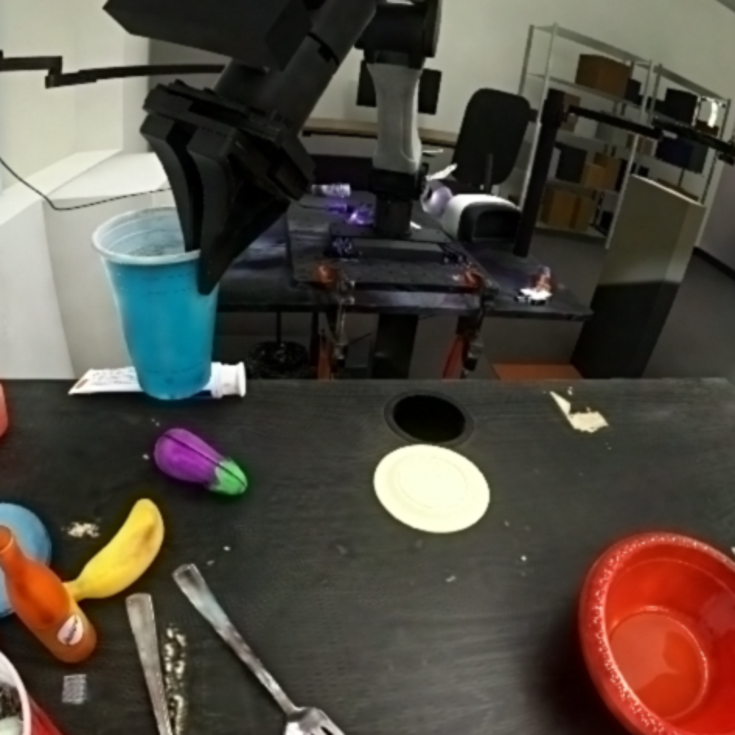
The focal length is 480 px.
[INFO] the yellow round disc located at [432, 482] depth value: 0.381 metres
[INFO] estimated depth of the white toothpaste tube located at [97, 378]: 0.423 metres
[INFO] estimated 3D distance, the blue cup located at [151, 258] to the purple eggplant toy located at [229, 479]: 0.169 metres
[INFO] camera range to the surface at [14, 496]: 0.307 metres
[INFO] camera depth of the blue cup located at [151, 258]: 0.253 metres
